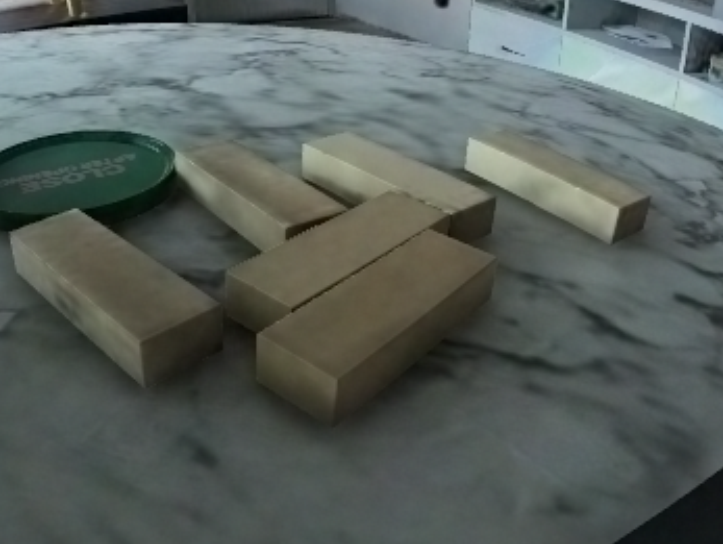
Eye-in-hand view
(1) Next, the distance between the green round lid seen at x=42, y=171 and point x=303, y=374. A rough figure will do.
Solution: About 0.17m apart.
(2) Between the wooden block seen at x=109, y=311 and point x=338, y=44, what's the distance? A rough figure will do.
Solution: That's roughly 0.37m.
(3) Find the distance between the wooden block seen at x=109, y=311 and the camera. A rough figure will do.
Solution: Somewhere near 0.17m.
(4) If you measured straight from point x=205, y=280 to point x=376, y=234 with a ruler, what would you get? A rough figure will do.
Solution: Straight line: 0.05m.
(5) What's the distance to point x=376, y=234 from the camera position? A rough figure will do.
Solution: Somewhere near 0.21m.
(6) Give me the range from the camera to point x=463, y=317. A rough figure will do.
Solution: Its depth is about 0.20m.
